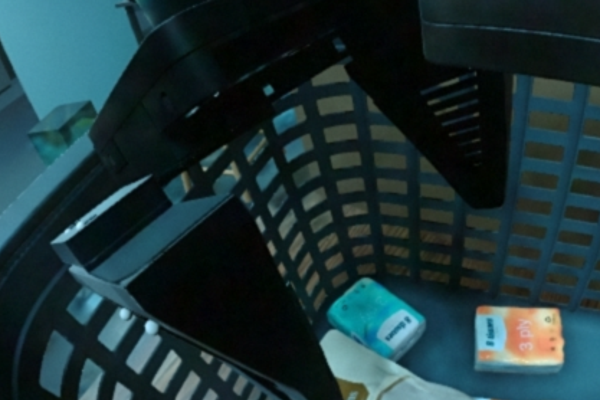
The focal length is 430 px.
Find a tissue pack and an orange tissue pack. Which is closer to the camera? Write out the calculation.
Tissue pack: pixel (386, 312), depth ≈ 35.0 cm
Orange tissue pack: pixel (518, 341), depth ≈ 31.1 cm
Comparison: 31.1 < 35.0
Answer: orange tissue pack
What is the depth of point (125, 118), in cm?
7.6
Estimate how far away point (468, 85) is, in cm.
13.7
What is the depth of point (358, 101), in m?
0.282
